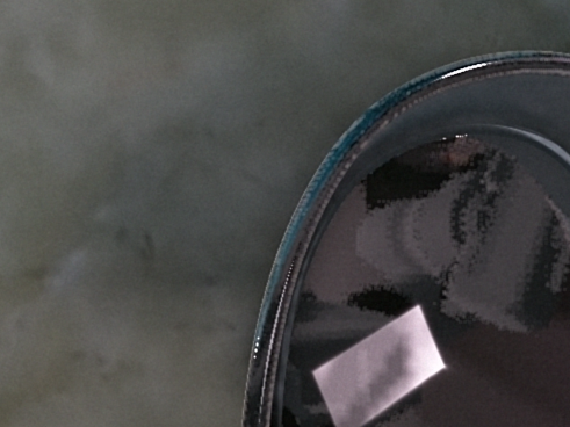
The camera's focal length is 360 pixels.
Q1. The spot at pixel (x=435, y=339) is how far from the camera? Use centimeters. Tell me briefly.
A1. The depth is 9.7 cm.

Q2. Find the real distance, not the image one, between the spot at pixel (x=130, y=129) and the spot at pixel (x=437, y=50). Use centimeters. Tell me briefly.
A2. Straight line: 9.9 cm.

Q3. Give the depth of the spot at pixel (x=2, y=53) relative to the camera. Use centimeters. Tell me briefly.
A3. That's 11.0 cm.

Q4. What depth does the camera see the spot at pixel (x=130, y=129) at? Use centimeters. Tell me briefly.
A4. The depth is 11.0 cm.

